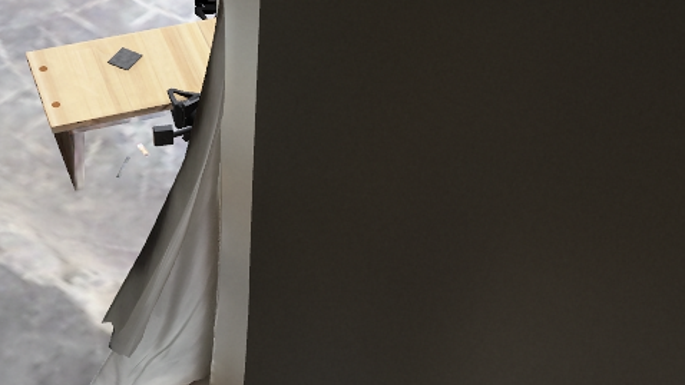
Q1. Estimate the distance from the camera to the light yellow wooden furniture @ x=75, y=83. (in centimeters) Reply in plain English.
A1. Maybe 294cm.

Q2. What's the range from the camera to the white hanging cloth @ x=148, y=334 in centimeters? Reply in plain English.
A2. The depth is 204cm.

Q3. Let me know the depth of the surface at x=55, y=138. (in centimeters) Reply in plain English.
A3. It's 320cm away.

